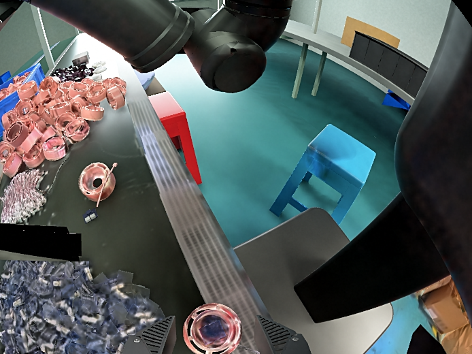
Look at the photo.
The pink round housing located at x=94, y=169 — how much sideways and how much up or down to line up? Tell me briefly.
Roughly 185 mm to the left and 174 mm up.

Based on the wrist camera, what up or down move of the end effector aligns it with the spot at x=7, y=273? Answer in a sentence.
Go 12 mm up.

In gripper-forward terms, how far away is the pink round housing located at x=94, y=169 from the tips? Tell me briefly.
About 105 mm.

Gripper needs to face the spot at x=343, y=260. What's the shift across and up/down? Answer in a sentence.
Shift 260 mm to the right and 11 mm up.

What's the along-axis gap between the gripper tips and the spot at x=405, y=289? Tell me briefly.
Roughly 40 mm.

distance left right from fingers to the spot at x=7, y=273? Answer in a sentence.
That's 307 mm to the left.

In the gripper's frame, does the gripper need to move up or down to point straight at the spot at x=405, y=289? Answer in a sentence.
For pointing at the spot at x=405, y=289, the required vertical shift in the end effector's frame is down.

